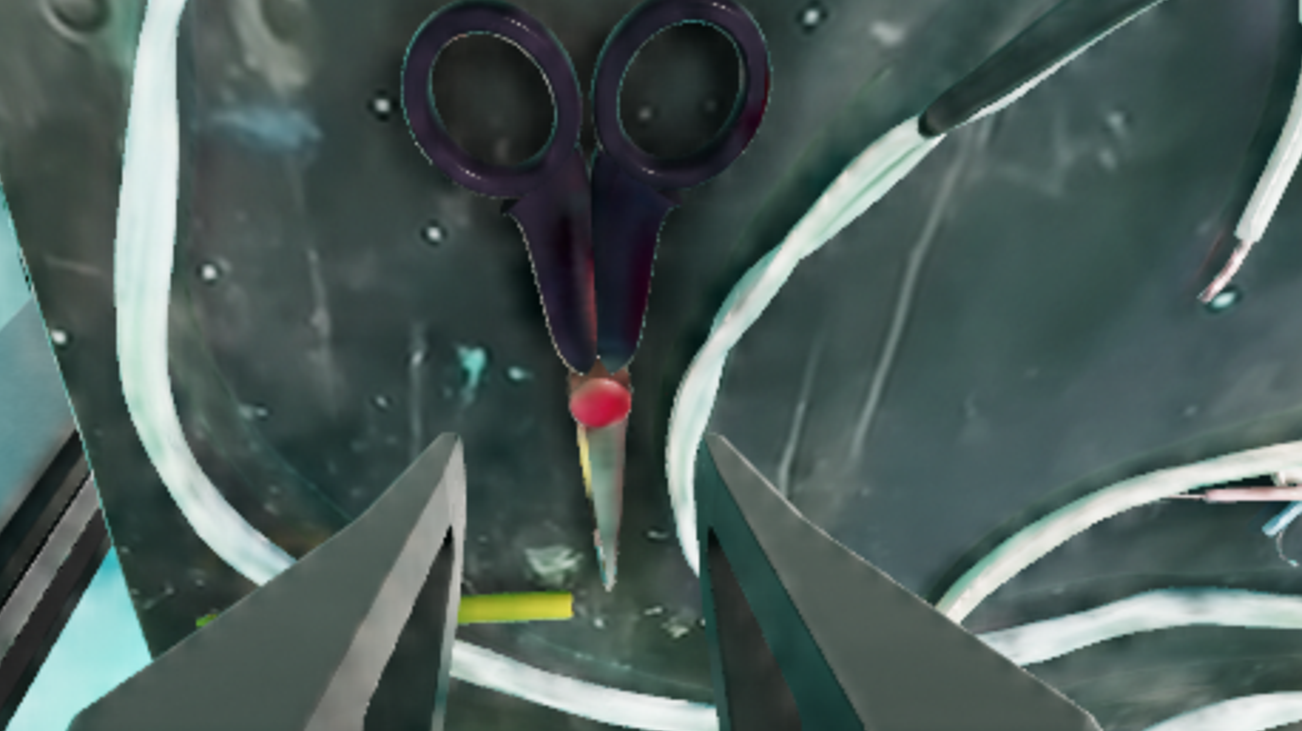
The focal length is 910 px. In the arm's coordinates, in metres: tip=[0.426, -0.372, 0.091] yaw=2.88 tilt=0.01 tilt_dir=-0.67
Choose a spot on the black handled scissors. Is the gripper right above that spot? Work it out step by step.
Black handled scissors: pixel (578, 283)
Spot straight below the gripper: (581, 344)
Gap right in the picture ~ -0.001 m
Gap up in the picture ~ 0.013 m
Picture right, in the arm's axes = (cos(yaw), sin(yaw)) = (cos(2.88), sin(2.88)) = (-0.966, 0.259)
Picture up, in the arm's axes = (-sin(yaw), cos(yaw)) = (-0.259, -0.966)
Move = gap right * picture right + gap up * picture up = -0.001 * (-0.966, 0.259) + 0.013 * (-0.259, -0.966) = (-0.002, -0.013) m
Target = tip + move = (0.426, -0.372) + (-0.002, -0.013) = (0.424, -0.385) m
Distance to move = sqrt((-0.002)**2 + (-0.013)**2) = 0.013 m
Lined up (within 0.02 m)? 0.013 < 0.02, so yes
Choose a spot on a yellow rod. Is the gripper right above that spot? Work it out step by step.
Yellow rod: pixel (535, 601)
Spot straight below the gripper: (581, 344)
Gap right in the picture ~ -0.011 m
Gap up in the picture ~ -0.079 m
Picture right, in the arm's axes = (cos(yaw), sin(yaw)) = (cos(2.88), sin(2.88)) = (-0.966, 0.259)
Picture up, in the arm's axes = (-sin(yaw), cos(yaw)) = (-0.259, -0.966)
Move = gap right * picture right + gap up * picture up = -0.011 * (-0.966, 0.259) + (-0.079) * (-0.259, -0.966) = (0.031, 0.073) m
Target = tip + move = (0.426, -0.372) + (0.031, 0.073) = (0.457, -0.299) m
Distance to move = sqrt(0.031**2 + 0.073**2) = 0.079 m
Lined up (within 0.02 m)? 0.079 >= 0.02, so no
